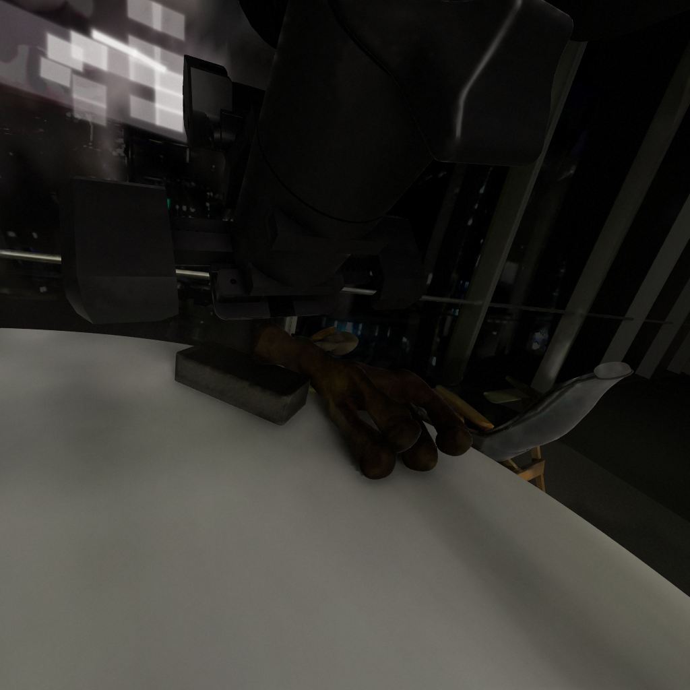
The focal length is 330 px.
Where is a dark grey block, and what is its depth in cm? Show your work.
Position in the image: (199, 368)
Edge pixels: (176, 356), (304, 405)
Size in the image = √((304 − 176)² + (405 − 356)²) = 137 px
Actual size ≈ 13.1 cm
Distance from the camera = focal length × actual size / size in the image = 330 × 13.1 / 137 = 31.6 cm
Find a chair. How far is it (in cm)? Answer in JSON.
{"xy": [524, 431], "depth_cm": 144.1}
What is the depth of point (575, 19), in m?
0.082
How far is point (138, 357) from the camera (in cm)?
34.9
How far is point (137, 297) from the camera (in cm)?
13.5
